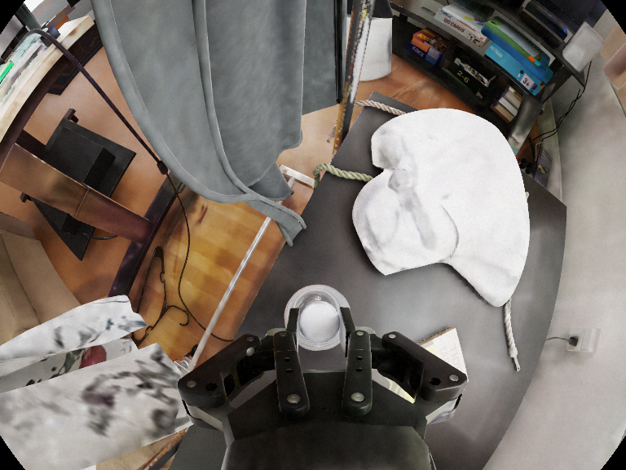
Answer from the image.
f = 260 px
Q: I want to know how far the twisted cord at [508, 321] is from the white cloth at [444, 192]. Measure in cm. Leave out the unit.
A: 26.2
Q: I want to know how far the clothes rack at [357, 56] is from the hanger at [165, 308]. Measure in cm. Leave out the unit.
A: 92.5
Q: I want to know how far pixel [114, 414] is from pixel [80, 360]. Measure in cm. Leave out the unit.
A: 13.0
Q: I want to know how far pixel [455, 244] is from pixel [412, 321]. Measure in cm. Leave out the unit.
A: 14.0
